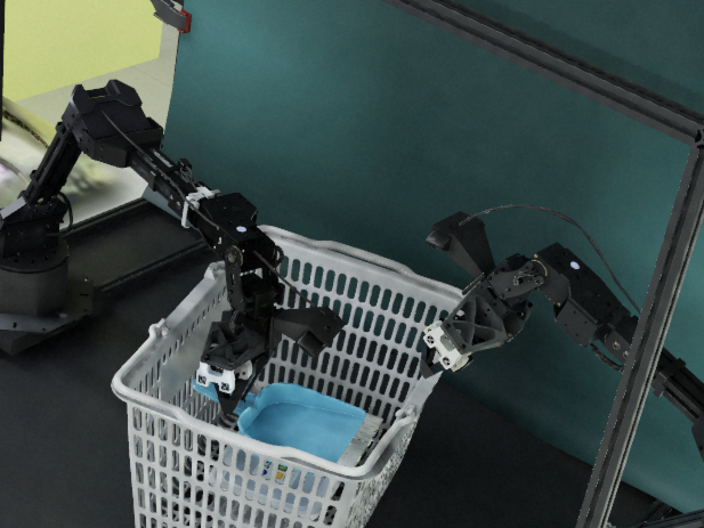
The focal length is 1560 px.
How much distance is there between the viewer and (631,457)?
7.207ft

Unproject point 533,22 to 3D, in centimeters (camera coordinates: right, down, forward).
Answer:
(24.6, -32.9, 209.7)

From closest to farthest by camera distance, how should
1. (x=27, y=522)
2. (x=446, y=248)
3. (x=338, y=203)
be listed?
1. (x=446, y=248)
2. (x=27, y=522)
3. (x=338, y=203)

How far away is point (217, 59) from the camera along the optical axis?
249.7 centimetres

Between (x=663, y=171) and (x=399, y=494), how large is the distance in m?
0.57

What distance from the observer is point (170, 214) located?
2.67m

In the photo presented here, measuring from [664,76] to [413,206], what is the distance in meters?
0.49

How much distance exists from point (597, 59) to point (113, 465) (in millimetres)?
838

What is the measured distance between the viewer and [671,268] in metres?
1.21

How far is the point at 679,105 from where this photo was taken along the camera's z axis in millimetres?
1171

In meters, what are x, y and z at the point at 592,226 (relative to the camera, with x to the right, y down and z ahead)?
(0.334, -0.052, 2.145)

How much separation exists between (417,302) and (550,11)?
435 mm

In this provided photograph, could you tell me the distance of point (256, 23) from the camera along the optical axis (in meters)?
2.42

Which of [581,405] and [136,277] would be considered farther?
[136,277]

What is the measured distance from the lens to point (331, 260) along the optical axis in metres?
2.16

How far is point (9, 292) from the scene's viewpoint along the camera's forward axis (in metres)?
2.25

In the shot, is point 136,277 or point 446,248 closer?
point 446,248
